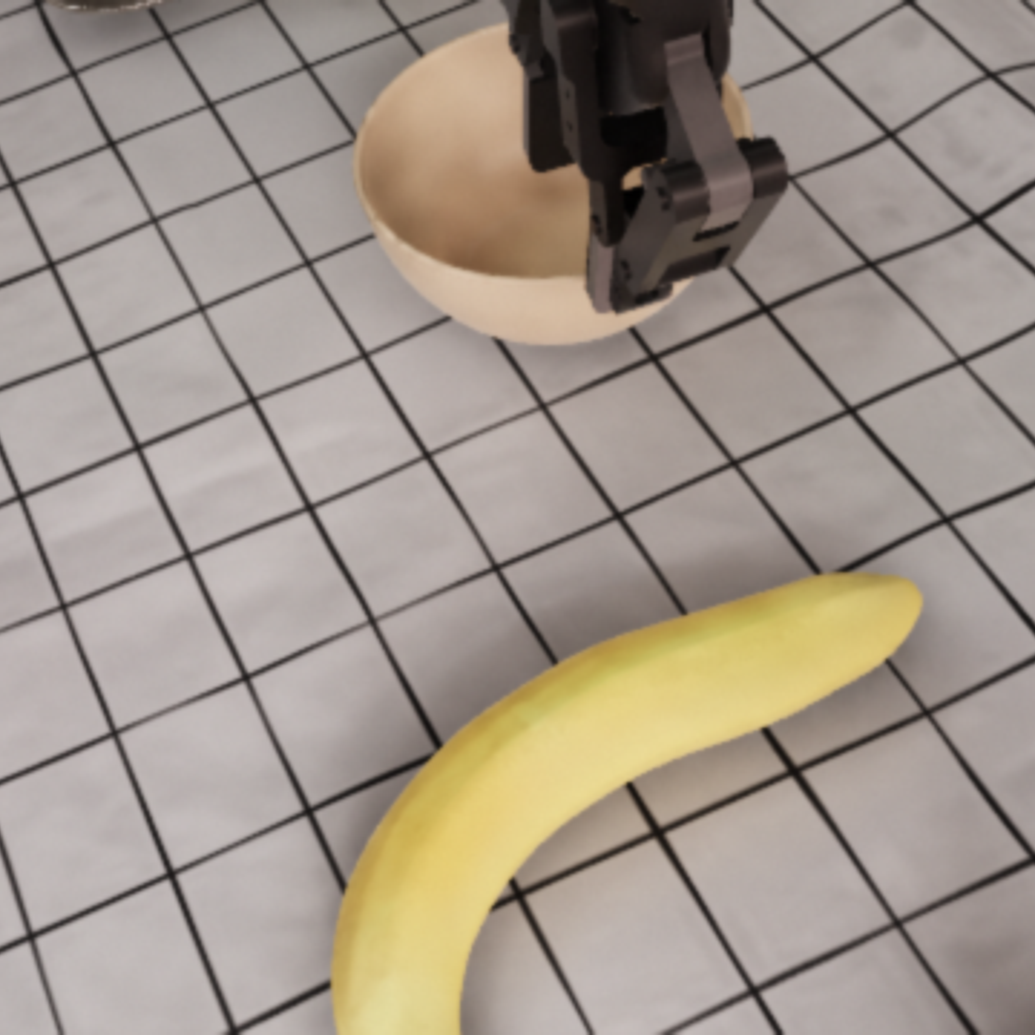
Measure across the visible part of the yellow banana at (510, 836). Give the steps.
Real size ≈ 16.0 cm
Edges: (330, 994), (805, 578)
Size in pixels = √((805 - 330)² + (994 - 578)²) = 631 px
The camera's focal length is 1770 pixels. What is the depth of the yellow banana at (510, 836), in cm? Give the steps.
Distance from the camera = focal length · real size / size in pixels = 1770 · 16.0 / 631 = 44.9 cm
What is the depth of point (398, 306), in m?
0.575
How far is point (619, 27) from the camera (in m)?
0.355
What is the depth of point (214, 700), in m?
0.492
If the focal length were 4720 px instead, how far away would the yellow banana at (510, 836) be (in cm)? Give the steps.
Distance from the camera = focal length · real size / size in pixels = 4720 · 16.0 / 631 = 119.7 cm
